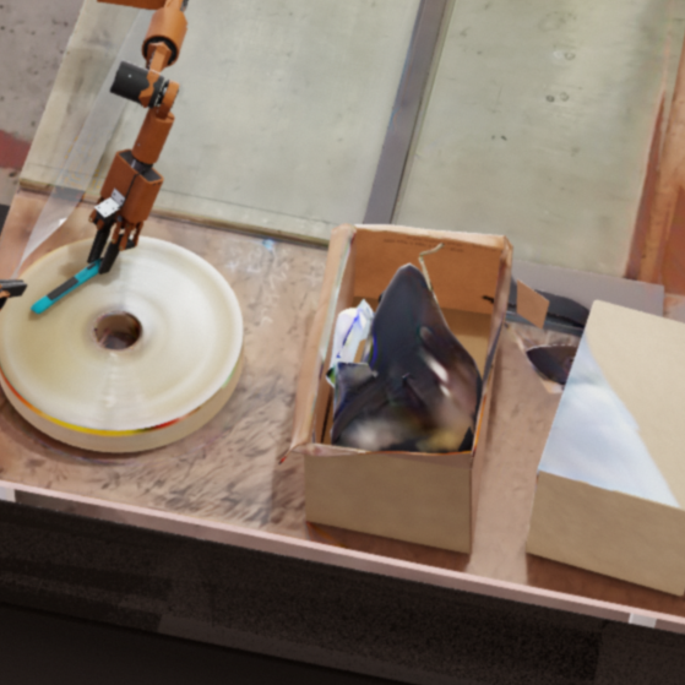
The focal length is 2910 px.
what depth is the closed beige carton at (661, 480) at
Options: 4.26m | 2.58m | 1.57m
4.26m

what depth is the teal utility knife at (61, 292) at
Options: 14.59m | 8.22m | 25.91m | 4.63m
4.63m

what depth is the dark straightedge bar at (401, 112) at
Options: 4.92m | 7.97m | 3.03m | 1.87m
4.92m

what depth is the spot at pixel (145, 3) at
Options: 2.10m | 3.14m | 4.69m
4.69m

what depth is the open brown cardboard box at (386, 487) at
Options: 2.61m | 7.30m | 4.36m | 1.56m
4.36m

